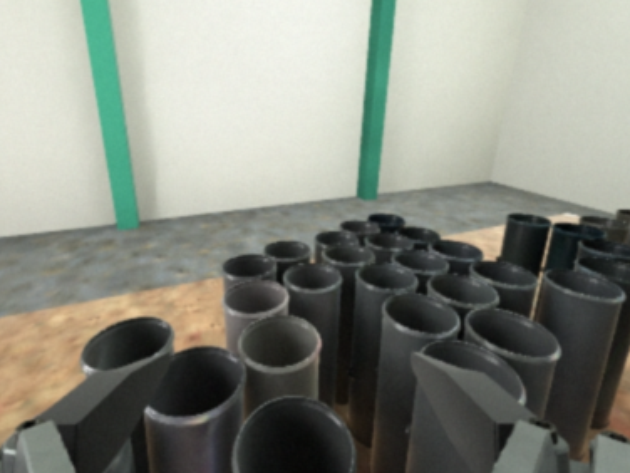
(1) How far are the gripper fingertips from the spot at (501, 331)? (in cm) Return JSON.
Solution: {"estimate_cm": 37.1}
(2) Check the wrist cam and decide if the hand goes up or down to aim at the spot at (190, 460). Return JSON.
Solution: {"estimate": "down"}
(3) In a straight line, how far is the spot at (268, 329) from the fingertips? (in cm) Return JSON.
Solution: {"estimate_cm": 25.2}
(4) Along the tool's pointing axis, how far past the tip is the spot at (190, 460)? (in cm) Return JSON.
Solution: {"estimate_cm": 11.7}
(5) Measure the sideways offset of the spot at (190, 460) from the jaws. (in cm) Return JSON. Use signs: + is right.
Solution: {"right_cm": -8.3}
